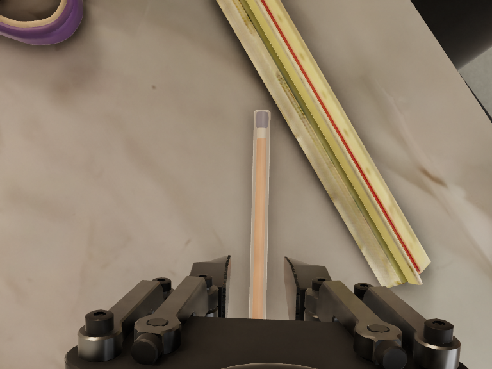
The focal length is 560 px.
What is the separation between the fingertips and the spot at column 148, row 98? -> That's about 94 millimetres.
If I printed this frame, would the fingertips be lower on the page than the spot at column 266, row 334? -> No.
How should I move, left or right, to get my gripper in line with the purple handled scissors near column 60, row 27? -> That's left.
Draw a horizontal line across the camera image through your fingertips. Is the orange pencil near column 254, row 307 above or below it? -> In the camera image, the orange pencil near column 254, row 307 is below the fingertips.
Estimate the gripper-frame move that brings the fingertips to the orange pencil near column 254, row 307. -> Move the gripper 1 millimetre left, 23 millimetres down and 6 millimetres forward.
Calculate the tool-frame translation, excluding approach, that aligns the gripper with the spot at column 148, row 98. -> In gripper coordinates, pointing the fingers straight at the spot at column 148, row 98 calls for a shift of 51 millimetres left and 71 millimetres up.
